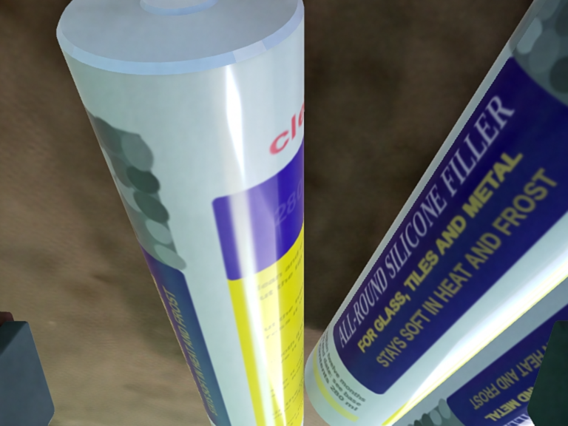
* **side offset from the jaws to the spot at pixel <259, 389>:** Left by 0.010 m
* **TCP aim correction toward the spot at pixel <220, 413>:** Left by 0.026 m, down by 0.100 m
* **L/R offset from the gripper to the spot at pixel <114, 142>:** Left by 0.034 m
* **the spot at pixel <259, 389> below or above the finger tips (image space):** Below
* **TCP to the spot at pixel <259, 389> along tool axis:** 0.053 m
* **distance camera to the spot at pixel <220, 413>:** 0.186 m
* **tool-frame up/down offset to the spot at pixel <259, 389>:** Down by 0.076 m
